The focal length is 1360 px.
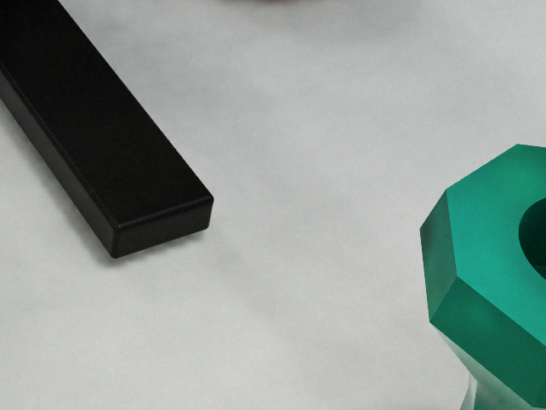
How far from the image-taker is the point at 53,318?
30.01 inches

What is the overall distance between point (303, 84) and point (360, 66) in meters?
0.051

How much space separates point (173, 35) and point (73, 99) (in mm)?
145

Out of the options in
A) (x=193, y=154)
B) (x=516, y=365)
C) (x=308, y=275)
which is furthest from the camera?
(x=193, y=154)

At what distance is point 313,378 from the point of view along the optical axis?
76.4 cm

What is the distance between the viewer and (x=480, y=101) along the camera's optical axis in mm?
971

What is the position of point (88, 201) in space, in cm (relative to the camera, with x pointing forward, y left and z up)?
(79.4, 10.9, 0.2)

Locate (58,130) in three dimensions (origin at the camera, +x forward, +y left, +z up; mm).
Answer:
(822, 131, 45)

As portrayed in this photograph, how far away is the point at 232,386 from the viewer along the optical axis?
0.750 m

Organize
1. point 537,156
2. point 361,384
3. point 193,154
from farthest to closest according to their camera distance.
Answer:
1. point 193,154
2. point 361,384
3. point 537,156

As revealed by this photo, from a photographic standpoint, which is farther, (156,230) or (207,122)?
(207,122)

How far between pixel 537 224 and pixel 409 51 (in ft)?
1.394

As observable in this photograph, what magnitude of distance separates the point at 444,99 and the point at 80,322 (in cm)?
33.8

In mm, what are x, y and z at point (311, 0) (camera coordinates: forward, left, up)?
(1026, -29, 154)

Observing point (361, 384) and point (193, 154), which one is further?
point (193, 154)

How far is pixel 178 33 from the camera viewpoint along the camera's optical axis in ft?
3.181

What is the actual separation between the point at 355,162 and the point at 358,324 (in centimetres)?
14.2

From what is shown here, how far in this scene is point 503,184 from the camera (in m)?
0.582

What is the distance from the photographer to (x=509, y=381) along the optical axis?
536mm

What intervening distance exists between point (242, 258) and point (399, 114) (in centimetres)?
18.9

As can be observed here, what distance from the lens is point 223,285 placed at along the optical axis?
0.803 meters

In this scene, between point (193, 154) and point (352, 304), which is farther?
point (193, 154)

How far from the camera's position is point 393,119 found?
941 millimetres
